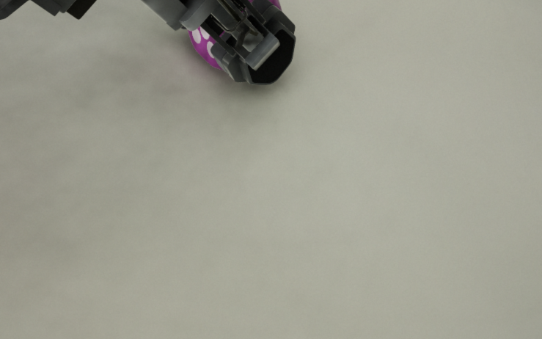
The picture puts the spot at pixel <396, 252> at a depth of 24.7 centimeters.
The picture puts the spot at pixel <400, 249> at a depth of 24.9 centimeters.
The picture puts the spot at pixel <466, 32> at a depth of 37.2 centimeters.
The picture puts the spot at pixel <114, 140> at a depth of 27.1 centimeters.
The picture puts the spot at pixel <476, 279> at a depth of 24.3 centimeters.
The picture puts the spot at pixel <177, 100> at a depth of 29.5 centimeters.
